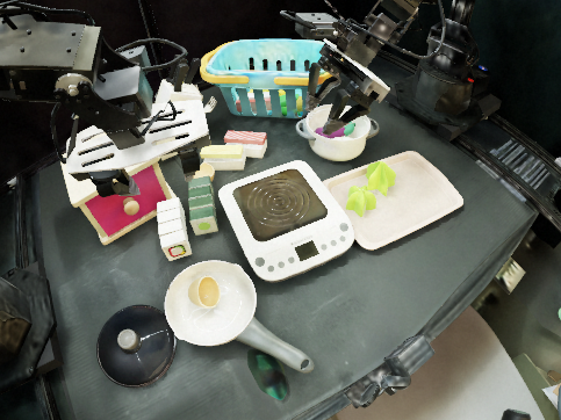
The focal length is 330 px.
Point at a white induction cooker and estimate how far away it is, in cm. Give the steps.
Location: (294, 216)
Edge pixels: (238, 241), (334, 197)
Size in the image = √((334 - 238)² + (241 - 197)²) = 106 px
True size ≈ 15.5 cm
Depth = focal length × true size / size in the image = 330 × 15.5 / 106 = 48.3 cm
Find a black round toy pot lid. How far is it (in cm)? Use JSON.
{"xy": [120, 353], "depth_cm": 37.9}
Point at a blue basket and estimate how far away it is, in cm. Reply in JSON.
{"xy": [265, 80], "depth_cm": 55.7}
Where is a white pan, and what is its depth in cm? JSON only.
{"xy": [235, 319], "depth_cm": 40.7}
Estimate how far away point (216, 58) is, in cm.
61.9
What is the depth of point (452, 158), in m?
0.54
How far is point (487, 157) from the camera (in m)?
0.51
